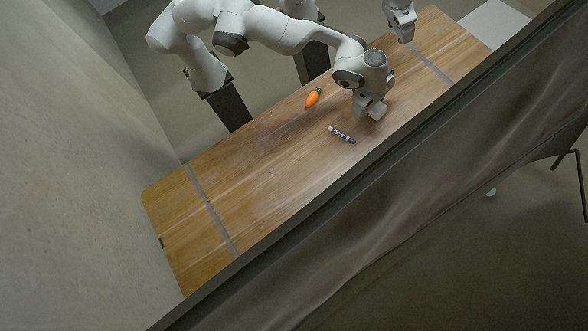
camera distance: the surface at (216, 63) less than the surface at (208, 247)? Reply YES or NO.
NO
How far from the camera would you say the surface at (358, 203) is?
0.56 m
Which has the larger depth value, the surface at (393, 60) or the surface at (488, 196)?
the surface at (488, 196)
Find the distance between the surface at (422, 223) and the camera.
1.17 m
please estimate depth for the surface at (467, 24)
2.17 m
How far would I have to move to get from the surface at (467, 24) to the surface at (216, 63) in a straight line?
1.55 m
